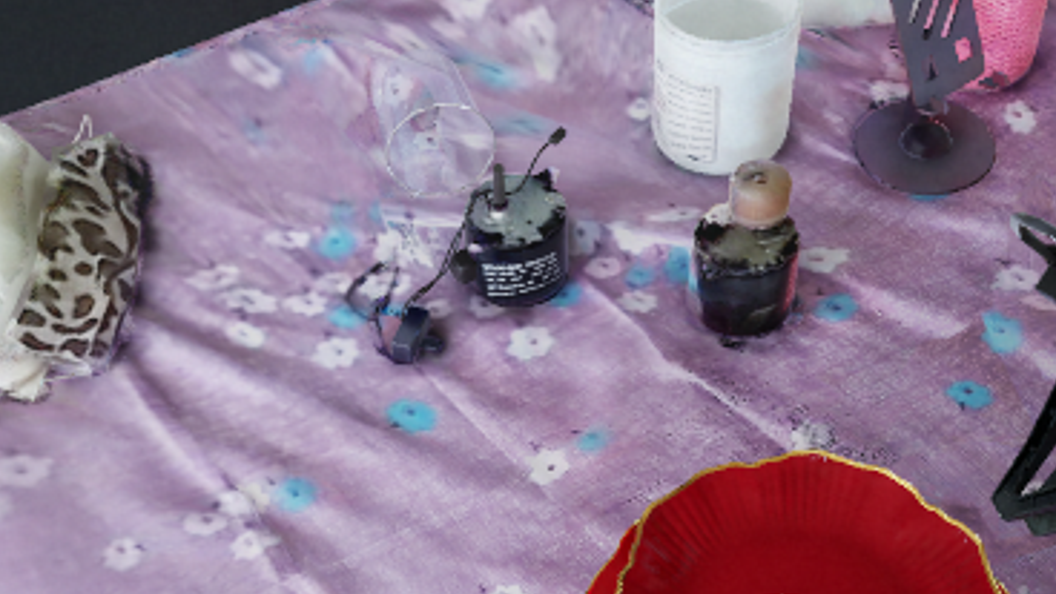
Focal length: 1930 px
The breadth of the black motor near (x=750, y=233) is about 6.0 cm.
The white plastic jar lies at roughly 112.4 cm from the camera.
The actual length of the black motor near (x=750, y=233) is close to 10.0 cm.
Between the red plate near (x=750, y=561) and the dark grey stand near (x=945, y=139), the distance is 38.6 cm.
Checking the leopard print fabric against the red plate near (x=750, y=561), the farther from the camera turns out to be the leopard print fabric.
